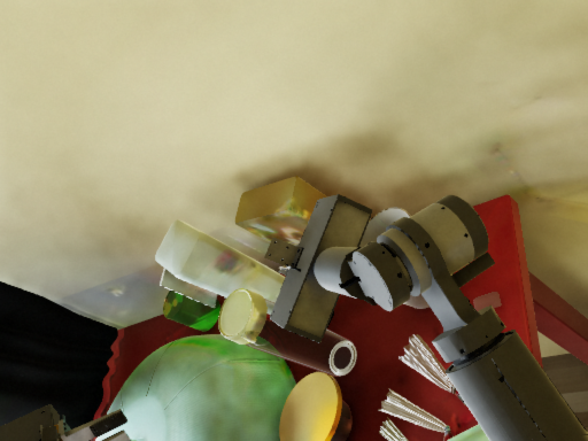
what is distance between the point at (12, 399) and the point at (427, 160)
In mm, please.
Roughly 1070 mm.
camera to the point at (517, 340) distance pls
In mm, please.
Somewhere near 439 mm.
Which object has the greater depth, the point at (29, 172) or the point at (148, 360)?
The point at (148, 360) is more distant.
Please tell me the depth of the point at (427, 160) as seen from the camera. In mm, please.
Roughly 829 mm from the viewpoint.
